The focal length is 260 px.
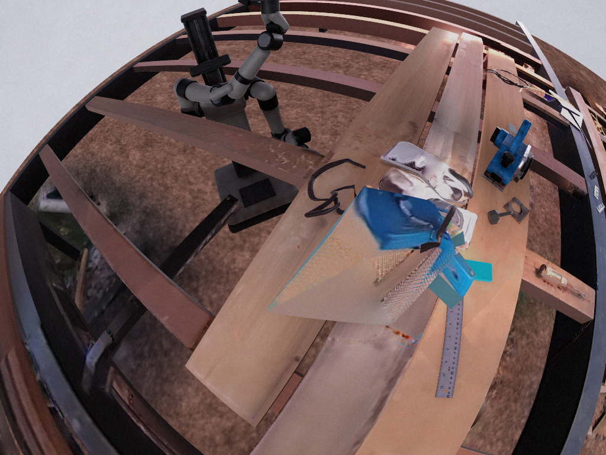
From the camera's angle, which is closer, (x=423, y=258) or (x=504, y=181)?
(x=423, y=258)

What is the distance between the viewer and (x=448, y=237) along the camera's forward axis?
37.5 centimetres

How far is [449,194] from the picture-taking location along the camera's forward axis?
50.0 cm

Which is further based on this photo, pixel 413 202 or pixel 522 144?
pixel 522 144

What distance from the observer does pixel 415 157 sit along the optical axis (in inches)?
21.35

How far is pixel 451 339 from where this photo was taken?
0.423 metres

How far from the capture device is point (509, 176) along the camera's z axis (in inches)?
21.72

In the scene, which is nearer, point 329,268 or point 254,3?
point 329,268

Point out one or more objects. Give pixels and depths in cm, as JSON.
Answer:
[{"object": "metal ruler", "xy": [451, 321], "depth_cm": 44.0}, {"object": "work glove", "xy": [447, 185], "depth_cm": 50.4}, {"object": "screwdriver", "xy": [548, 274], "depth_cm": 44.7}, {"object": "blue power planer", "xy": [505, 168], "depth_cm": 56.3}]

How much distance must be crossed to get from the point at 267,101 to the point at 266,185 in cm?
61.0

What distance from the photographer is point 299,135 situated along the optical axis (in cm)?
96.8

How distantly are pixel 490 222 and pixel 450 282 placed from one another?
0.289 m

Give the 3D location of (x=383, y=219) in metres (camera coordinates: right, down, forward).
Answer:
(0.125, -0.012, 0.396)

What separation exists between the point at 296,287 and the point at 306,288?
0.071 ft

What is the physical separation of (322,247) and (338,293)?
0.245 feet

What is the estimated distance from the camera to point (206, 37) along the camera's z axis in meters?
0.862

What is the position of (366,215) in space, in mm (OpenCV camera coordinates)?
(99, -18, 402)

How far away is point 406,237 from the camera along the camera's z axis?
0.365m
